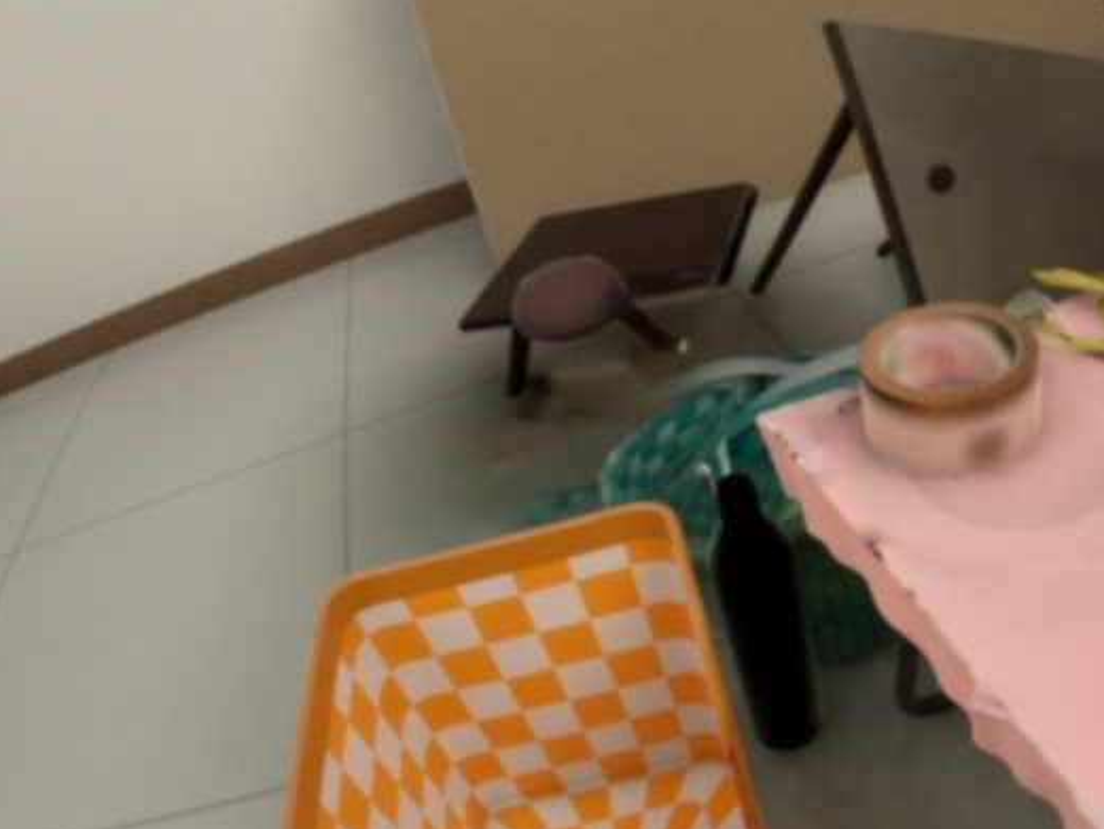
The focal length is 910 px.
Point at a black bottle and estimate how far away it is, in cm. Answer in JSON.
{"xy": [776, 651], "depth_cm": 59.9}
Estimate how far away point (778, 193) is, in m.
1.578
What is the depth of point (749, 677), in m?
0.622
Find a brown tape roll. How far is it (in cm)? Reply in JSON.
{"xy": [931, 442], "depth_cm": 45.0}
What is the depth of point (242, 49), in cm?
164.5
